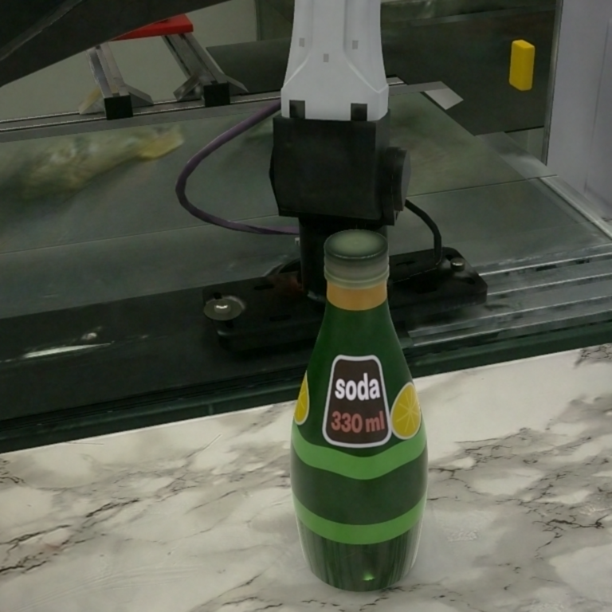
Operator: From the camera's point of view, is pixel (107, 357) or the green bottle at (359, 392) farther away?
A. the green bottle at (359, 392)
B. pixel (107, 357)
Robot: B.
Operator: Is it pixel (111, 399) or pixel (465, 578) that's farther from the camera?
A. pixel (465, 578)
B. pixel (111, 399)
Robot: B.
Operator: Checking: how far is pixel (366, 183) from my camera right now?
A. 58.8 centimetres
B. 31.0 centimetres
Robot: A.
Operator: Could you estimate how far pixel (501, 210) is from the camera?
A. 41.4 centimetres
B. 85.3 centimetres
C. 20.1 centimetres
D. 9.8 centimetres
Robot: B.
Operator: Which of pixel (29, 252) and pixel (594, 358) is the camera farther from?
A. pixel (594, 358)
B. pixel (29, 252)
Robot: B.
